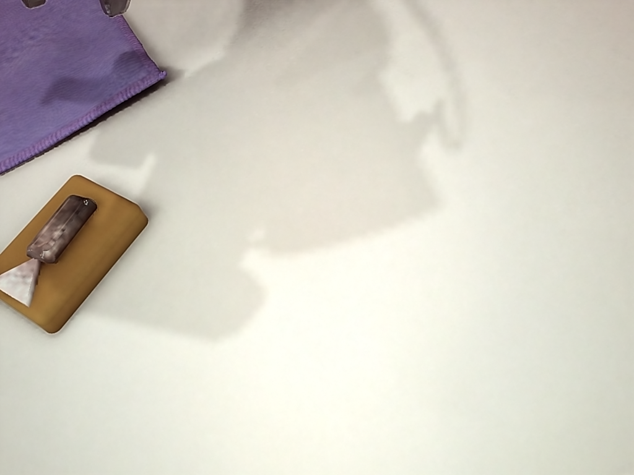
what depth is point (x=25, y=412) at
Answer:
Roughly 0.222 metres
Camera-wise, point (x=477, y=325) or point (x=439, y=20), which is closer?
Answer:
Point (x=477, y=325)
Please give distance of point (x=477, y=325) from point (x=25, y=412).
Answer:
Roughly 0.163 metres
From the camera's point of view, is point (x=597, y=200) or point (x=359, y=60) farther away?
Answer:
Point (x=359, y=60)
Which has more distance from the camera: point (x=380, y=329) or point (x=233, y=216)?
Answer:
Point (x=233, y=216)
